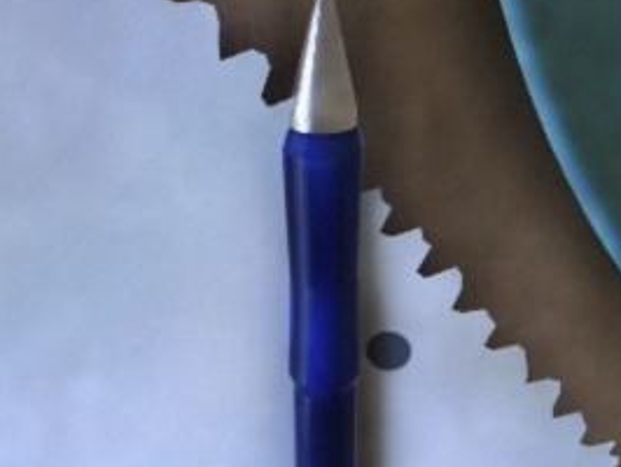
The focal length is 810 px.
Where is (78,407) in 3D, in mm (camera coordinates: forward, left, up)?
(129, 36, -28)

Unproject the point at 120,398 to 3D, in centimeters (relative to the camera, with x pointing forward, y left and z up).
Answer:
(12.8, 3.0, -2.6)

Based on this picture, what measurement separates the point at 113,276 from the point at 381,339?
4.0 cm

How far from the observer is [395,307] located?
116mm

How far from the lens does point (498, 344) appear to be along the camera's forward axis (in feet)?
0.471

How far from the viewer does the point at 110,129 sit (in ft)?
0.352

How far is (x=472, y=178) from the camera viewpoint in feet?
0.431

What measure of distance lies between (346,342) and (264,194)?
2.4 centimetres

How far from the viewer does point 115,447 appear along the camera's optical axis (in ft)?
0.436

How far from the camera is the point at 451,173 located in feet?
0.431

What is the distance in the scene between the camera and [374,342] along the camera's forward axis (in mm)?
119

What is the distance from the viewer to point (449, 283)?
0.114 meters

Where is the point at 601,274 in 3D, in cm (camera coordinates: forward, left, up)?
(13.7, -5.0, -0.7)

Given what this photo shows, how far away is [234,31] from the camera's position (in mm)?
124
